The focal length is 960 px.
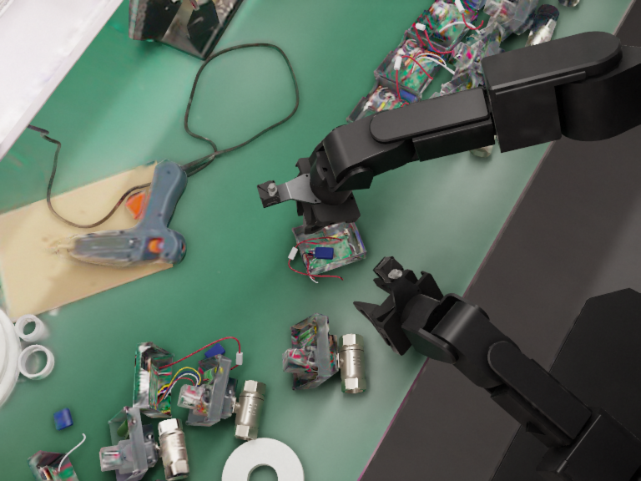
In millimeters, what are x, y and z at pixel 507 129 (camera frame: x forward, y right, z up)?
(1182, 231, 137)

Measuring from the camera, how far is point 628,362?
188.4cm

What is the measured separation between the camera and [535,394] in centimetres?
117.4

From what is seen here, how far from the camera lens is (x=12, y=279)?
1.449 meters

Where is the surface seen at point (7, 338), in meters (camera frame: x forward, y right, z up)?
(1.395, -0.457, -0.143)

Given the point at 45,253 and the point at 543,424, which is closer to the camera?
the point at 543,424

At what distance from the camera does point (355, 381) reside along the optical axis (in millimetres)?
1324

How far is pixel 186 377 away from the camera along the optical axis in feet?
4.365

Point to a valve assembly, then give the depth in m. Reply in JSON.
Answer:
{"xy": [135, 442], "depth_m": 1.277}

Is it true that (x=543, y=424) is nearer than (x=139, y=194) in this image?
Yes

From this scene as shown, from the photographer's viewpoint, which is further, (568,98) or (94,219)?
(94,219)

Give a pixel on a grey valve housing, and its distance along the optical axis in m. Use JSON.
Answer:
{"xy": [310, 343], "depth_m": 1.342}

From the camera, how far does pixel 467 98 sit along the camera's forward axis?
119.0 cm

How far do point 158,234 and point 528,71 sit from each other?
59.4cm

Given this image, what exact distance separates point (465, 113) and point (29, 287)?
0.707 metres

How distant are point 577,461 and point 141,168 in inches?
30.77

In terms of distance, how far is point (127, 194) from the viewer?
1.480 meters

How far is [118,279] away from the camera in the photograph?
143.7 cm

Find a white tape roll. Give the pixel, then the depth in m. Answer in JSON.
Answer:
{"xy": [263, 452], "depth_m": 1.316}

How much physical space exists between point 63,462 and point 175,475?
0.564 ft
